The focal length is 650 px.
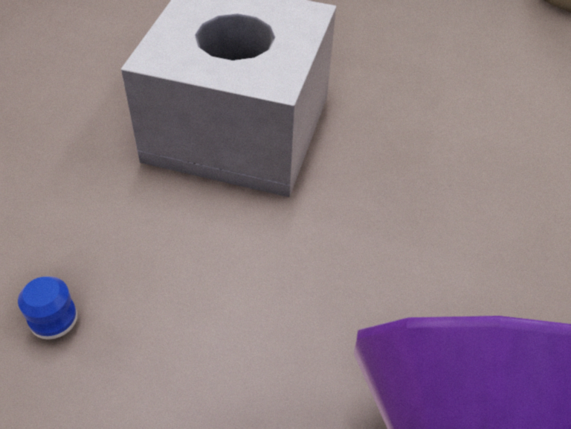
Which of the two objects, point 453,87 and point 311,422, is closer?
point 311,422

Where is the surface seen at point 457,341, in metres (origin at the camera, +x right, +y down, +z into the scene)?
(0.029, 0.021, 0.109)

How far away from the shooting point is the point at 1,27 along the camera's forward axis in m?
0.274

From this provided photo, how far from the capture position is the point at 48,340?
7.10 inches

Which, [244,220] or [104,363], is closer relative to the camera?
[104,363]

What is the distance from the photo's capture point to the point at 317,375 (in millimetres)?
176

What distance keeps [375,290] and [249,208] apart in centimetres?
5.0

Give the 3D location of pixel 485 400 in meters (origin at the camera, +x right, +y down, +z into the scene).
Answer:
(0.033, 0.031, 0.108)

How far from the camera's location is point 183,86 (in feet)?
0.632

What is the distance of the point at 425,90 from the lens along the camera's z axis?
25.6 centimetres

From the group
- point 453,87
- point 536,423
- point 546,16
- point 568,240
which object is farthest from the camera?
point 546,16

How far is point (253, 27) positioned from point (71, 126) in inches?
3.01

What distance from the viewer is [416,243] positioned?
0.206 metres

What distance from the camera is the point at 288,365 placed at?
178mm

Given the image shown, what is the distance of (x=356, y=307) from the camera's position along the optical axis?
19.0cm

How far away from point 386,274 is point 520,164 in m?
0.072

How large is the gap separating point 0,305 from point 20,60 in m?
0.117

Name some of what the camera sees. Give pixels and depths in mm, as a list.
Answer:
- block (183, 75): 193 mm
- blue faceted cylinder (48, 313): 169 mm
